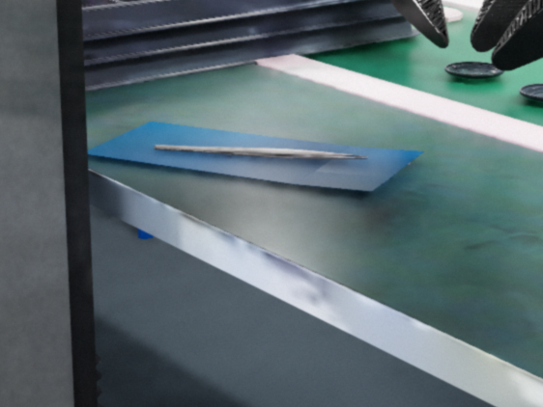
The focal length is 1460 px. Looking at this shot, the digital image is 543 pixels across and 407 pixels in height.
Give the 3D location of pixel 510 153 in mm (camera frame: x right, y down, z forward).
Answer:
(147, -31, 899)

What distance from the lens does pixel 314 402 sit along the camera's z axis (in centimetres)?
219.7

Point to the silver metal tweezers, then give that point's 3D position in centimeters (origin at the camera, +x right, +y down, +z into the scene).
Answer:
[296, 154], at (1.5, -2.9, 87.8)

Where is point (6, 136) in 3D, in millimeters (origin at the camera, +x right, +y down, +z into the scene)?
(-131, -33, 727)

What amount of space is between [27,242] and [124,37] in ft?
1.14

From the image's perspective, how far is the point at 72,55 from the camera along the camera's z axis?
74.1 cm

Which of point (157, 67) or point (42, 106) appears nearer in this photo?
point (42, 106)

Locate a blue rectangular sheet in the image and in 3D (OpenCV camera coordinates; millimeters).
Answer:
[385,159], at (68, -26, 868)

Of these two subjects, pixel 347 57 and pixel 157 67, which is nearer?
pixel 157 67

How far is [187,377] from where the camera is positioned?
228.1cm

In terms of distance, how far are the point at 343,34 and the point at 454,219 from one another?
0.44 m

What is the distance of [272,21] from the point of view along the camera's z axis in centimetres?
114.4

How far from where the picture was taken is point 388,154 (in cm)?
87.8

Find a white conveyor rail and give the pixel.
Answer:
(512, 128)

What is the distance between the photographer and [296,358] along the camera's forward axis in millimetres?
2350

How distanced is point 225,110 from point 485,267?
1.088ft

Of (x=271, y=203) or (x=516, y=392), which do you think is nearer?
(x=516, y=392)

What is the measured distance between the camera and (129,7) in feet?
3.48

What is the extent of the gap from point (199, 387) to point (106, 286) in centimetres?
46.0

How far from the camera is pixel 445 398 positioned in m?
2.21
